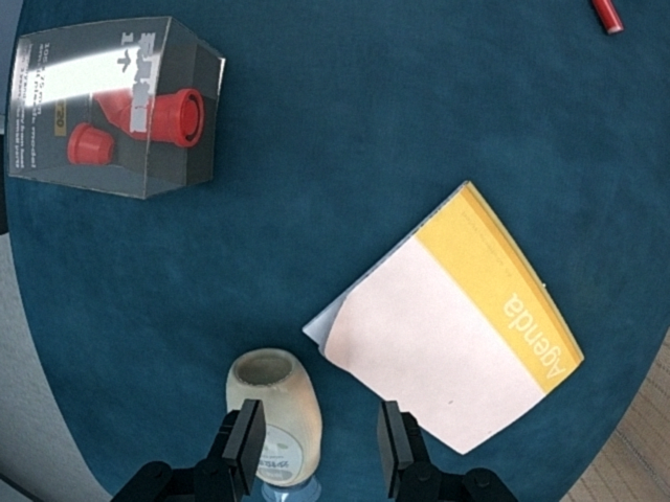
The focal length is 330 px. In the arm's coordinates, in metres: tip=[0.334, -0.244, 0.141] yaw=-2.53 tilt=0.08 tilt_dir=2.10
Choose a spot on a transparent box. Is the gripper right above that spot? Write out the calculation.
Transparent box: pixel (200, 161)
Where the gripper would land: (326, 317)
Gap right in the image ≈ -0.069 m
Gap up in the image ≈ 0.103 m
Image right, in the arm's axes = (cos(yaw), sin(yaw)) = (cos(-2.53), sin(-2.53)) = (-0.819, -0.574)
Image up, in the arm's axes = (-sin(yaw), cos(yaw)) = (0.574, -0.819)
Move = gap right × image right + gap up × image up = -0.069 × (-0.819, -0.574) + 0.103 × (0.574, -0.819) = (0.116, -0.045) m
New position = tip + move = (0.334, -0.244) + (0.116, -0.045) = (0.450, -0.289) m
Distance to move = √(0.116² + (-0.045)²) = 0.124 m
Lined up (within 0.02 m)? 0.124 ≥ 0.02, so no
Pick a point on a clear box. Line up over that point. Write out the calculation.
Clear box: pixel (113, 138)
Where the gripper would land: (326, 317)
Gap right in the image ≈ -0.089 m
Gap up in the image ≈ 0.119 m
Image right, in the arm's axes = (cos(yaw), sin(yaw)) = (cos(-2.53), sin(-2.53)) = (-0.819, -0.574)
Image up, in the arm's axes = (-sin(yaw), cos(yaw)) = (0.574, -0.819)
Move = gap right × image right + gap up × image up = -0.089 × (-0.819, -0.574) + 0.119 × (0.574, -0.819) = (0.141, -0.046) m
New position = tip + move = (0.334, -0.244) + (0.141, -0.046) = (0.475, -0.290) m
Distance to move = √(0.141² + (-0.046)²) = 0.148 m
Lined up to begin with (within 0.02 m)? 0.148 ≥ 0.02, so no
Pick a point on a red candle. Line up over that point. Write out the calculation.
Red candle: pixel (609, 13)
Where the gripper would land: (326, 317)
Gap right in the image ≈ 0.209 m
Gap up in the image ≈ 0.232 m
Image right, in the arm's axes = (cos(yaw), sin(yaw)) = (cos(-2.53), sin(-2.53)) = (-0.819, -0.574)
Image up, in the arm's axes = (-sin(yaw), cos(yaw)) = (0.574, -0.819)
Move = gap right × image right + gap up × image up = 0.209 × (-0.819, -0.574) + 0.232 × (0.574, -0.819) = (-0.038, -0.310) m
New position = tip + move = (0.334, -0.244) + (-0.038, -0.310) = (0.296, -0.554) m
Distance to move = √((-0.038)² + (-0.310)²) = 0.312 m
Lined up to begin with (within 0.02 m)? 0.312 ≥ 0.02, so no
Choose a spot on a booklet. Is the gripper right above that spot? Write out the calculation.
Booklet: pixel (494, 349)
Where the gripper would land: (326, 317)
Gap right in the image ≈ 0.125 m
Gap up in the image ≈ -0.030 m
Image right, in the arm's axes = (cos(yaw), sin(yaw)) = (cos(-2.53), sin(-2.53)) = (-0.819, -0.574)
Image up, in the arm's axes = (-sin(yaw), cos(yaw)) = (0.574, -0.819)
Move = gap right × image right + gap up × image up = 0.125 × (-0.819, -0.574) + (-0.030) × (0.574, -0.819) = (-0.120, -0.047) m
New position = tip + move = (0.334, -0.244) + (-0.120, -0.047) = (0.214, -0.291) m
Distance to move = √((-0.120)² + (-0.047)²) = 0.129 m
Lined up (within 0.02 m)? 0.129 ≥ 0.02, so no
